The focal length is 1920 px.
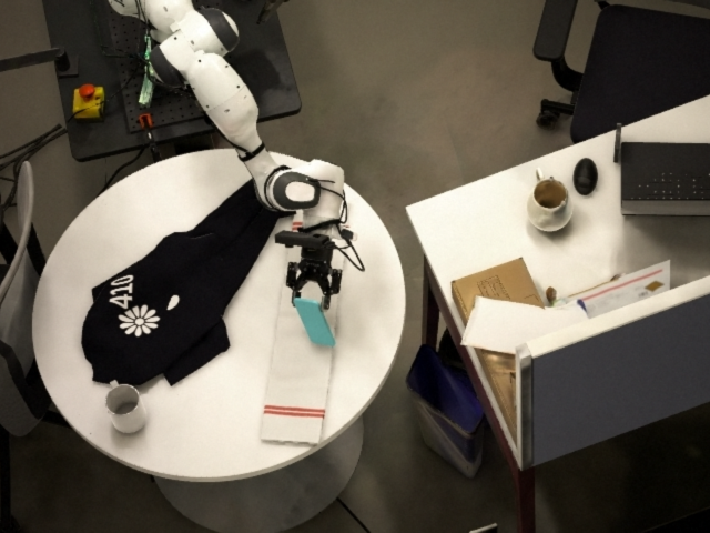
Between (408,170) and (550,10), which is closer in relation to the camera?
(550,10)

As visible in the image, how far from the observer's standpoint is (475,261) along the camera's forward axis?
468.7 cm

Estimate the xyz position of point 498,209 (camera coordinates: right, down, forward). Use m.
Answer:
(0.355, -0.141, 4.756)

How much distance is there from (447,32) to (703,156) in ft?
4.589

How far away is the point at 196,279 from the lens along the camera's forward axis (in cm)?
471.7

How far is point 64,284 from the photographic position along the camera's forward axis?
4746 mm

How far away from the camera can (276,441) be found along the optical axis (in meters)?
4.480

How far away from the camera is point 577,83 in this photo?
5353 mm

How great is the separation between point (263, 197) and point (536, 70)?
1.615 meters

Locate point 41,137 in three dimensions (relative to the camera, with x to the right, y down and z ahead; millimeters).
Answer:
(-955, -394, 5868)

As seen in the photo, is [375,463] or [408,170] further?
[408,170]

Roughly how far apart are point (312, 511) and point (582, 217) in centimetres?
112.2

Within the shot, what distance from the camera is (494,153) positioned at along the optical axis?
5722mm

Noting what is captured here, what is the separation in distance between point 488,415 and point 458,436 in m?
0.342

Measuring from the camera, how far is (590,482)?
5167mm

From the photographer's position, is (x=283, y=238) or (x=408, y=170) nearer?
(x=283, y=238)

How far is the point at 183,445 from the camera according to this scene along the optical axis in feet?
14.757

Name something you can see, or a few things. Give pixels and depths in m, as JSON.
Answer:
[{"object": "laptop", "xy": [677, 184], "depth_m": 4.732}, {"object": "phone", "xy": [312, 324], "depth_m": 4.530}, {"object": "computer mouse", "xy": [587, 178], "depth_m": 4.736}, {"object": "large cardboard box", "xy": [515, 279], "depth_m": 4.560}, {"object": "bin", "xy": [452, 438], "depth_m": 5.005}, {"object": "stop button", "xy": [81, 94], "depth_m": 4.915}]
